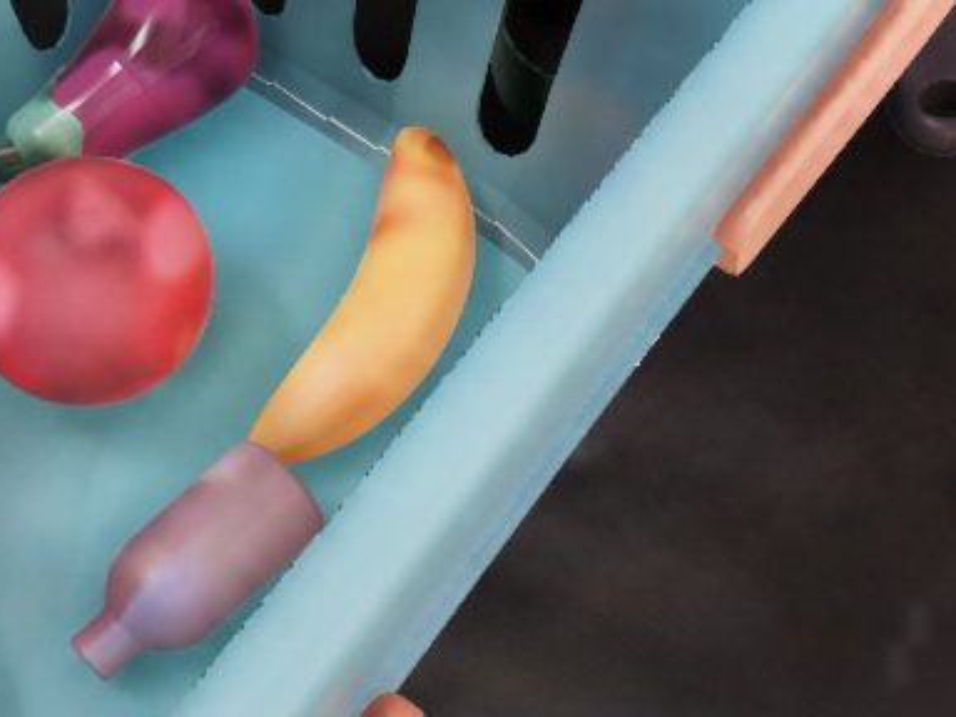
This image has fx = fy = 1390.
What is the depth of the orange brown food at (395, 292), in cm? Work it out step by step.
Physical size ≈ 6.3 cm
Endpoints: (314, 458), (458, 166)
Apparent size = √((458 − 314)² + (458 − 166)²) = 326 px
Depth = focal length × physical size / apparent size = 1390 × 6.3 / 326 = 26.9 cm
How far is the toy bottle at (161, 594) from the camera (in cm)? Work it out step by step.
Physical size ≈ 4.5 cm
Endpoints: (86, 661), (296, 475)
Apparent size = √((296 − 86)² + (661 − 475)²) = 281 px
Depth = focal length × physical size / apparent size = 1390 × 4.5 / 281 = 22.3 cm
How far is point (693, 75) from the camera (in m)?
0.137
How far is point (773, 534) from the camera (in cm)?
25.1
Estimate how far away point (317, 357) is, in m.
0.246
